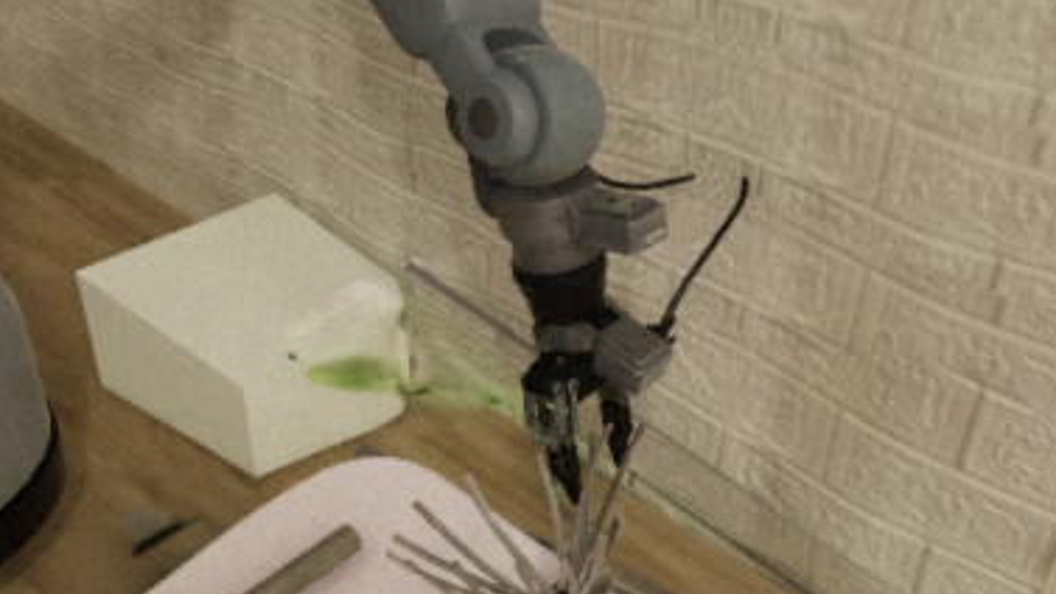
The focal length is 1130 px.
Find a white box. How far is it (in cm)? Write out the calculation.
Position in the image: (278, 334)
Edges: (118, 393), (397, 281)
Apparent size = √((397 − 118)² + (393 − 281)²) = 301 px
True size ≈ 31.5 cm
Distance from the camera = focal length × true size ÷ apparent size = 1130 × 31.5 ÷ 301 = 118.3 cm
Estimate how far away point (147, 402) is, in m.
1.184
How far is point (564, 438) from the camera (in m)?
0.831
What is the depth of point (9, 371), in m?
0.917
